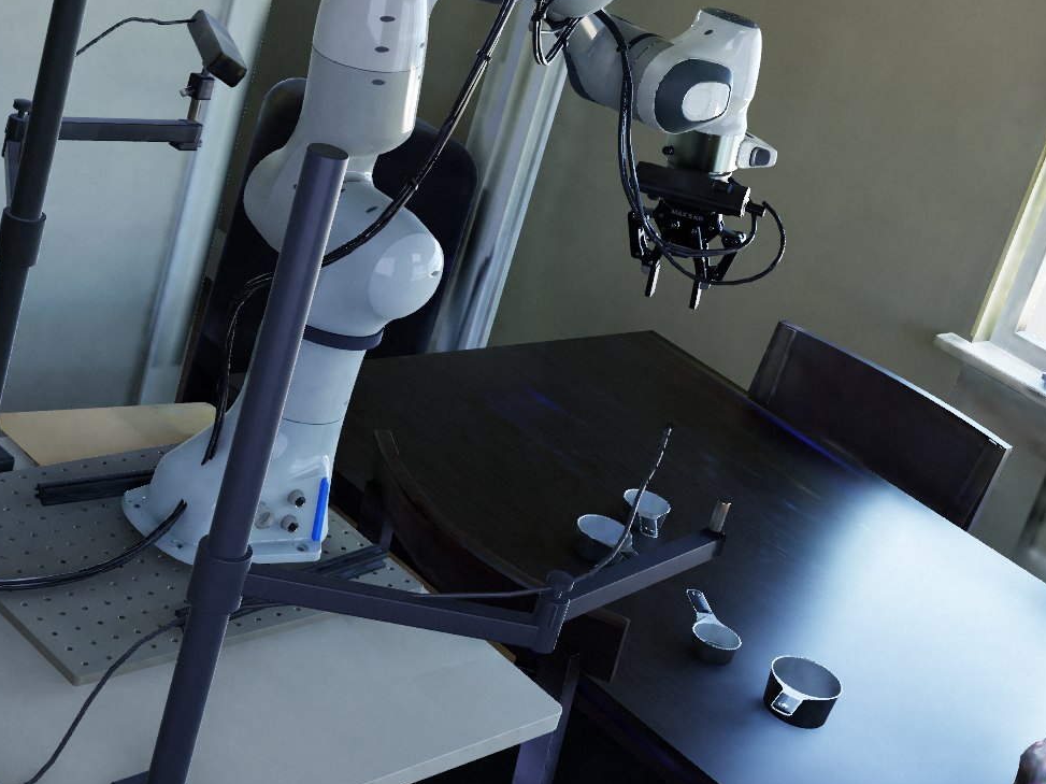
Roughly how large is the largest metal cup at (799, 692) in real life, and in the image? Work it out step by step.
Physical size ~ 8.0 cm
Edges: (768, 676), (831, 708)
Size in the image = sqrt((831 - 768)**2 + (708 - 676)**2) = 71 px
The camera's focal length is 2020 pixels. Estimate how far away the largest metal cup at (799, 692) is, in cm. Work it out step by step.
Distance = focal length * physical size / size in the image = 2020 * 8.0 / 71 = 227.6 cm
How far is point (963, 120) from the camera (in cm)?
355.0
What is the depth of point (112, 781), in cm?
173.2
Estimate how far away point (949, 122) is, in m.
3.570
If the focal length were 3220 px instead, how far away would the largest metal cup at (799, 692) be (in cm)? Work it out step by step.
Distance = focal length * physical size / size in the image = 3220 * 8.0 / 71 = 362.8 cm
